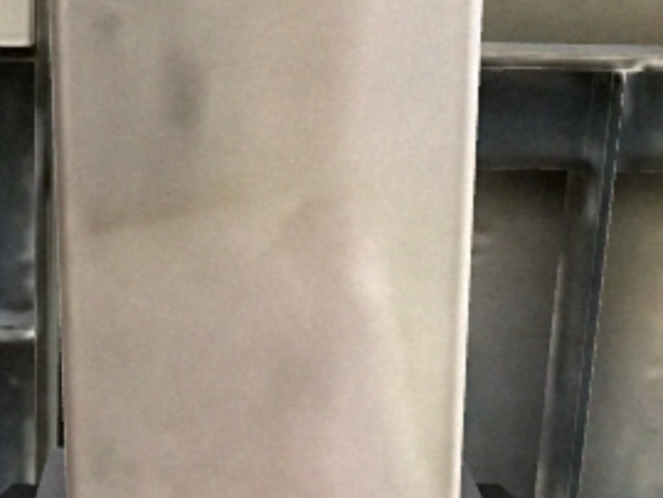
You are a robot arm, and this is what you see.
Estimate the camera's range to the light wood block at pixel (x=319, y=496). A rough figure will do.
The image puts the light wood block at pixel (x=319, y=496) at a depth of 14 centimeters.
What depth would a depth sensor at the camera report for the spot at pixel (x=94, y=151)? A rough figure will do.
From where the picture was taken, the spot at pixel (x=94, y=151) is about 12 centimeters away.
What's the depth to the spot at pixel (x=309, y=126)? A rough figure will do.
The range from the camera to the spot at pixel (x=309, y=126) is 13 centimeters.
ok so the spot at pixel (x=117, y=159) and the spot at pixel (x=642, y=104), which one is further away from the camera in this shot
Given the spot at pixel (x=117, y=159) and the spot at pixel (x=642, y=104), the farther one from the lens is the spot at pixel (x=642, y=104).
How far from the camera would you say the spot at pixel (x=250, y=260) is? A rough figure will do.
The camera sees the spot at pixel (x=250, y=260) at a depth of 13 centimeters.
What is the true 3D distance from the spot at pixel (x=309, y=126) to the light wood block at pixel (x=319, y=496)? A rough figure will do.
The spot at pixel (x=309, y=126) and the light wood block at pixel (x=319, y=496) are 4 centimeters apart.
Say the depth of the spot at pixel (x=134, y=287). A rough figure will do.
Looking through the camera, the spot at pixel (x=134, y=287) is about 13 centimeters away.
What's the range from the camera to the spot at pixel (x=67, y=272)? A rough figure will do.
The spot at pixel (x=67, y=272) has a depth from the camera of 13 centimeters.
